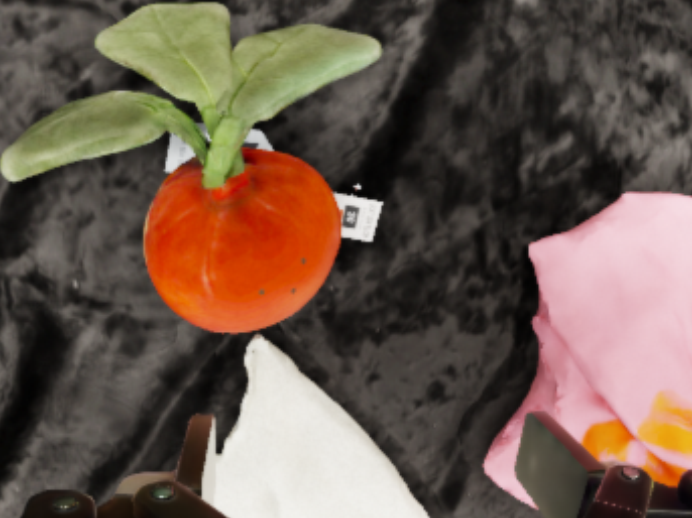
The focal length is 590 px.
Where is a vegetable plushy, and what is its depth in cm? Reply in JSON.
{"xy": [255, 271], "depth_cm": 21.6}
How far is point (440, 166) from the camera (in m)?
0.271
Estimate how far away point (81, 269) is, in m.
0.285
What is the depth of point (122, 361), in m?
0.292
